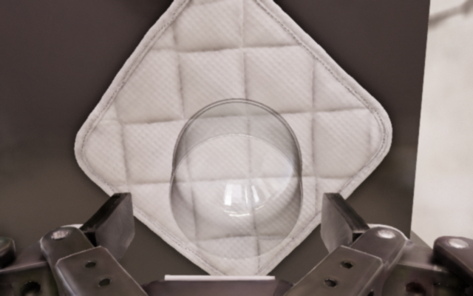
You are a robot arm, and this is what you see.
<question>Fingertips: closer than 300 mm to the spot at pixel [118, 71]? Write 1 for yes and 0 for no.</question>
<answer>1</answer>
<question>What side-to-side motion aligns the claw with the spot at pixel [289, 22]? Give it in millimetres. Use signs: + is right.</question>
<answer>45</answer>
<question>How far does the clear stemless glass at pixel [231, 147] sit from the gripper fingertips? Give it in millimetres.</question>
<answer>108</answer>
<question>What is the current distance between the fingertips and the spot at pixel [19, 123]? Give it in millimetres.</question>
<answer>223</answer>
<question>Tell me the distance between the camera and the spot at pixel [289, 22]. Give it in millimetres.</question>
<answer>253</answer>
